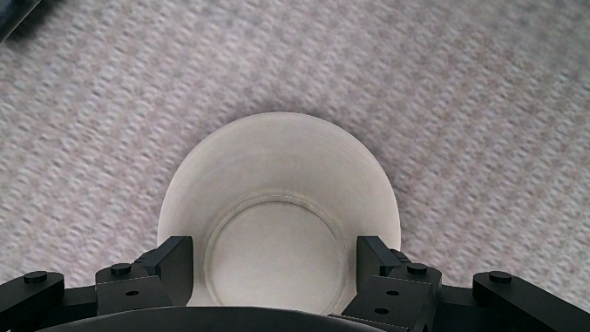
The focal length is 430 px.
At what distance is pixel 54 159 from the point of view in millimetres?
207

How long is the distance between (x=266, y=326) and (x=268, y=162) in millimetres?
134

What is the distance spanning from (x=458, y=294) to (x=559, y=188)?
0.138 meters

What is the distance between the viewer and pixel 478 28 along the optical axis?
205 millimetres

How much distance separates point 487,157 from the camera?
210 millimetres

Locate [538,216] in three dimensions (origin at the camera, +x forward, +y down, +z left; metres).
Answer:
(0.213, 0.025, -0.119)

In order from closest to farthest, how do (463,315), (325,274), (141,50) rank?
(463,315), (325,274), (141,50)

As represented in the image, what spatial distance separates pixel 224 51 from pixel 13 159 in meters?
0.115

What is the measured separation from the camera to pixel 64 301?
0.103 m

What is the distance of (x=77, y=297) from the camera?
0.105 meters

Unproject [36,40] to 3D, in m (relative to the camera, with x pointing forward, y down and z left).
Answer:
(0.203, -0.060, 0.124)

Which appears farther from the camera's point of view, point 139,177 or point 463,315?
point 139,177

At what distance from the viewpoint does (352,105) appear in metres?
0.207

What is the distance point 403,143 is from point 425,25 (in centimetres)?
5.7

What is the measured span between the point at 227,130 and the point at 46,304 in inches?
4.19

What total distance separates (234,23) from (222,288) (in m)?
0.122

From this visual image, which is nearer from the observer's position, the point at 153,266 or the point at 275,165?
the point at 153,266

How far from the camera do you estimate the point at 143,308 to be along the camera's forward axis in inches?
2.97

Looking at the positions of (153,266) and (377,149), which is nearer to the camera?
(153,266)

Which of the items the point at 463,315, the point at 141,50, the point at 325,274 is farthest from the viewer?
the point at 141,50

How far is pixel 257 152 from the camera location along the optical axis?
0.161 m

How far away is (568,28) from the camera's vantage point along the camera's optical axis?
205mm

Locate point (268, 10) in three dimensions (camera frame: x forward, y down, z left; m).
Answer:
(0.203, -0.074, 0.012)
